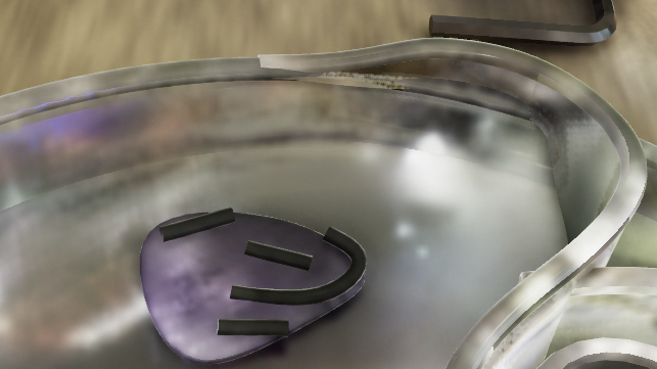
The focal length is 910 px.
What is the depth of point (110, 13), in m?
0.293
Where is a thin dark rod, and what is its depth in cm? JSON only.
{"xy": [464, 31], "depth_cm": 29.8}
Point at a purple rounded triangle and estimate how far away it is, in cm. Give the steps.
Position in the image: (192, 291)
Edges: (146, 303), (363, 248)
Apparent size = √((363 − 146)² + (303 − 248)²) = 224 px
True size ≈ 5.0 cm
Distance from the camera = focal length × true size ÷ apparent size = 910 × 5.0 ÷ 224 = 20.3 cm
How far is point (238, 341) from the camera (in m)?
0.195
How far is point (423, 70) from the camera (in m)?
0.220
